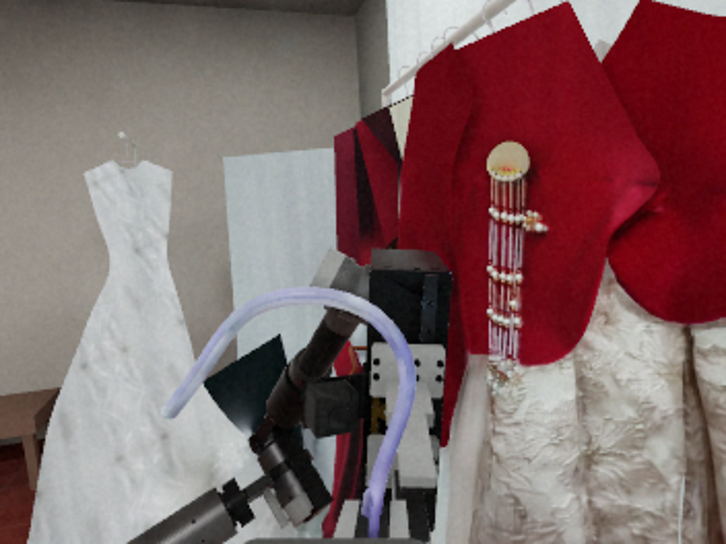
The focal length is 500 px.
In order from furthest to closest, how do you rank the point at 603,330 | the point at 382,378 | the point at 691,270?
the point at 603,330, the point at 691,270, the point at 382,378

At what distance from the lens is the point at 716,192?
21.85 inches

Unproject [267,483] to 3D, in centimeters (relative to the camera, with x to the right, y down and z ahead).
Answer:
(-12.3, 27.8, 68.2)

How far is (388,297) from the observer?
0.876 feet

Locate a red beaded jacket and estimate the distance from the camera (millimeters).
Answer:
(498, 170), 599 millimeters

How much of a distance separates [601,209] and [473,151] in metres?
0.169

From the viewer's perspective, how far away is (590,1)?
1005 mm

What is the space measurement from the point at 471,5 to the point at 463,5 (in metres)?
0.030

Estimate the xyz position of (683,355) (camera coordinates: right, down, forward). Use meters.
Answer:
(0.387, 0.101, 0.578)

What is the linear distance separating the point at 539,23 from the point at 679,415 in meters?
0.490

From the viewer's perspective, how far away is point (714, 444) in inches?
22.45

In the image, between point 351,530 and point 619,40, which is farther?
point 619,40

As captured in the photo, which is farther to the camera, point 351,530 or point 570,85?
point 570,85

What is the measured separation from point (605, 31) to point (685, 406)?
781 mm

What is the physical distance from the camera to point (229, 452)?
194.5 cm

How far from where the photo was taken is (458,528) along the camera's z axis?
2.356ft

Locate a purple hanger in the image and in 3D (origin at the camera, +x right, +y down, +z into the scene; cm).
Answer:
(267, 299), at (-2.3, 0.7, 12.6)

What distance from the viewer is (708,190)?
0.557 m

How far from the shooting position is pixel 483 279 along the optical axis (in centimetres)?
63.0
